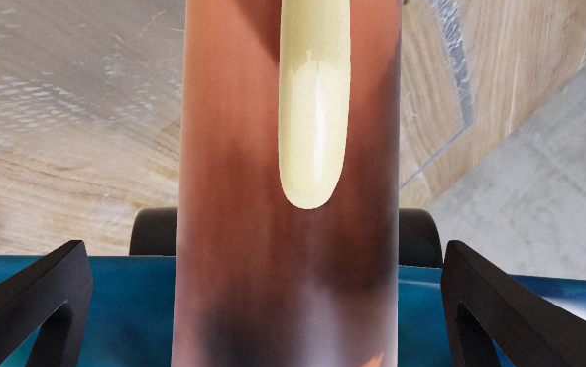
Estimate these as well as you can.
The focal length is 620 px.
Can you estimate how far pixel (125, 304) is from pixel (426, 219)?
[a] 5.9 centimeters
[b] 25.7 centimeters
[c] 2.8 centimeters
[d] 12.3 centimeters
[d] 12.3 centimeters
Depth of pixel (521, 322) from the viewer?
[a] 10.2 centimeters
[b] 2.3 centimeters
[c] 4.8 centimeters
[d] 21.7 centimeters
[a] 10.2 centimeters
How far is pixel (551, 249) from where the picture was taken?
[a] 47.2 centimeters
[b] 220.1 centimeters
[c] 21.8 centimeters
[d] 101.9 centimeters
[d] 101.9 centimeters
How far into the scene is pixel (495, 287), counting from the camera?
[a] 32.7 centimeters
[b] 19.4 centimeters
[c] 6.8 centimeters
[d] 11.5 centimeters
[d] 11.5 centimeters
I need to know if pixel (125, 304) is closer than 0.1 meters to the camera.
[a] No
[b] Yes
[a] No
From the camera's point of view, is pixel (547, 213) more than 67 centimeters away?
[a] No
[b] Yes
[b] Yes
